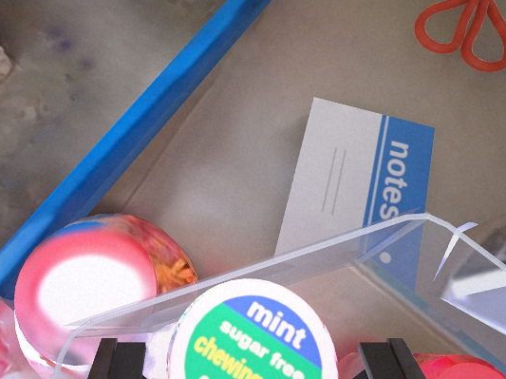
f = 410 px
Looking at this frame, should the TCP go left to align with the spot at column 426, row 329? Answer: No
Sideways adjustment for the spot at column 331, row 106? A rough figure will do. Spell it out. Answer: Right: thirteen centimetres
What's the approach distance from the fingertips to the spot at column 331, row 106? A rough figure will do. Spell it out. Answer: Thirty-six centimetres
